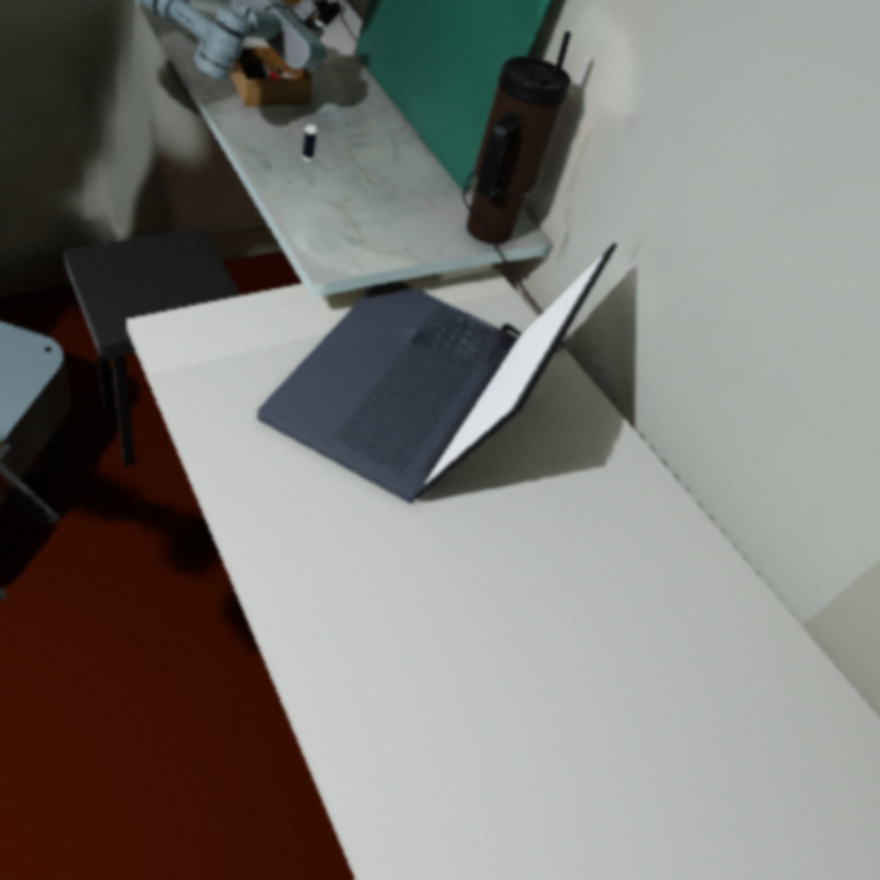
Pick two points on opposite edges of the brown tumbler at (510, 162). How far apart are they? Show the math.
Physical size ≈ 9.8 cm
Opposite edges: (478, 153), (540, 172)
Apparent size = √((540 - 478)² + (172 - 153)²) = 65 px
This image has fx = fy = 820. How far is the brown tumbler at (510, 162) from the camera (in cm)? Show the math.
Depth = focal length · physical size / apparent size = 820 · 9.8 / 65 = 123.6 cm
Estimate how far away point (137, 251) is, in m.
1.72
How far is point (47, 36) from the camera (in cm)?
178.6
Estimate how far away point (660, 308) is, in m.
1.14
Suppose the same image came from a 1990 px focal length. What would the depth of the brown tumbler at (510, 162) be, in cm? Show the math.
Depth = focal length · physical size / apparent size = 1990 · 9.8 / 65 = 300.0 cm
